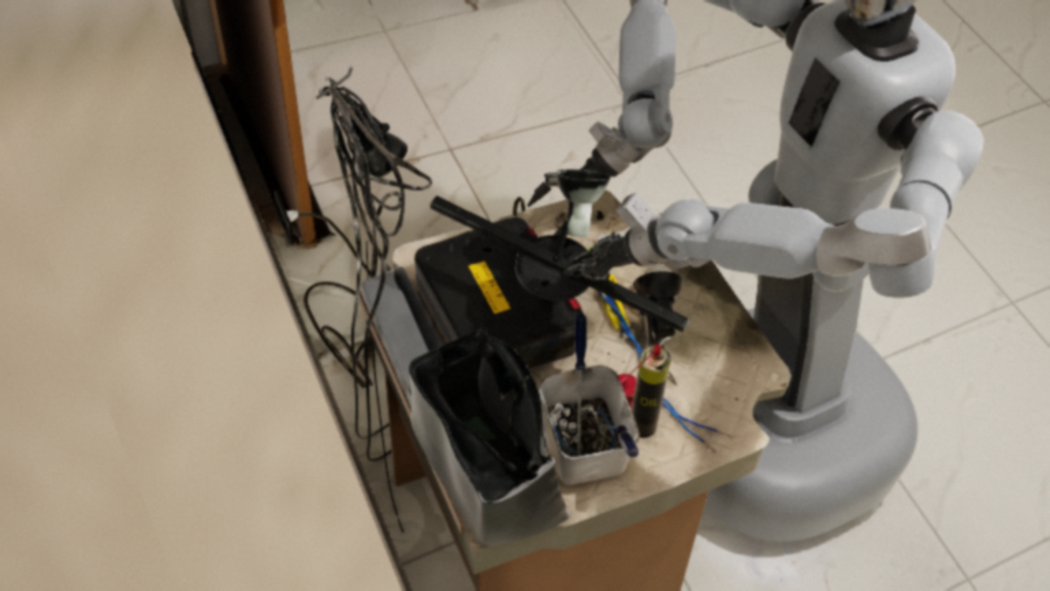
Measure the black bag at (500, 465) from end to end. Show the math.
Physical span ≈ 36.5 cm
Edges: (446, 343), (532, 536)
Span in pixels = √((532 - 446)² + (536 - 343)²) = 211 px
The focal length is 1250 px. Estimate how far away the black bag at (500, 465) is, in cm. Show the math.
Depth = focal length · physical span / span in pixels = 1250 · 36.5 / 211 = 216.2 cm
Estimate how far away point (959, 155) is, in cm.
196.4
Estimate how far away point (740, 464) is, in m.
2.32
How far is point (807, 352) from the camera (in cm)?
266.5
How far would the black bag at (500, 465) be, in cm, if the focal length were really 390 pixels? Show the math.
Depth = focal length · physical span / span in pixels = 390 · 36.5 / 211 = 67.5 cm
